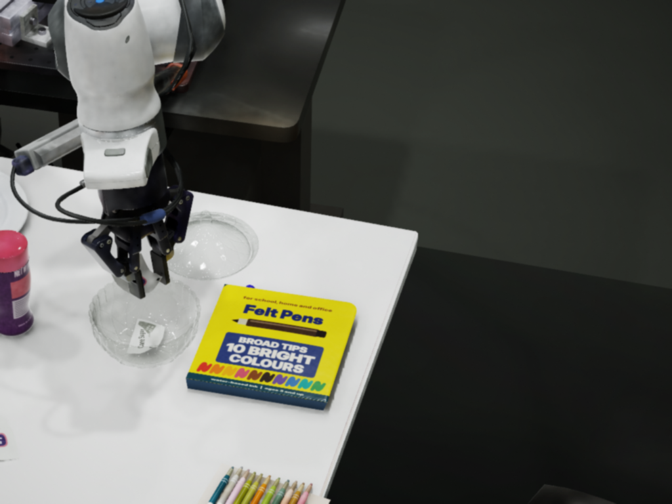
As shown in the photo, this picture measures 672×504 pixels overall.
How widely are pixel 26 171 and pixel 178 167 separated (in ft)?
0.549

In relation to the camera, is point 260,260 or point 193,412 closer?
point 193,412

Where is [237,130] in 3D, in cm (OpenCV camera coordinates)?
(-12.7, -15.5, 277.7)

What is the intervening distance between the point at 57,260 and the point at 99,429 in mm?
292

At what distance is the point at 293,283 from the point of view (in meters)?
2.538

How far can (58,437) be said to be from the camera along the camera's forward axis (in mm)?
2336

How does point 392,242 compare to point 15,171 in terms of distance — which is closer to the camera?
point 15,171

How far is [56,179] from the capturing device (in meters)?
2.679

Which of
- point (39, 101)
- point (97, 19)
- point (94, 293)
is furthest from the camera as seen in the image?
point (39, 101)

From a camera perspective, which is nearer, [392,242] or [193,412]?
[193,412]

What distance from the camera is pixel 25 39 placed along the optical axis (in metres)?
2.868

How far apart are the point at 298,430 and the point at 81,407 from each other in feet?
0.789

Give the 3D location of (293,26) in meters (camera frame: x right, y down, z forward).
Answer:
(-0.057, -0.305, 2.929)

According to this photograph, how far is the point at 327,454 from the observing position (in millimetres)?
2325

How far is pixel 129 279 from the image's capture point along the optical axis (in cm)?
234.9

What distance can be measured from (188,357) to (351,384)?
188mm

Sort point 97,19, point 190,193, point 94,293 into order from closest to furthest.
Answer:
point 97,19 → point 190,193 → point 94,293

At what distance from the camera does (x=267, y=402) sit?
2384 millimetres

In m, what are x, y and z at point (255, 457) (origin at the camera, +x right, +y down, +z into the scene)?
(-0.086, 0.220, 2.320)

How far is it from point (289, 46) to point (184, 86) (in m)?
0.173

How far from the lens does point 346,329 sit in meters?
2.452

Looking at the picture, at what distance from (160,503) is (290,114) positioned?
27.15 inches

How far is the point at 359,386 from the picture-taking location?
7.898ft
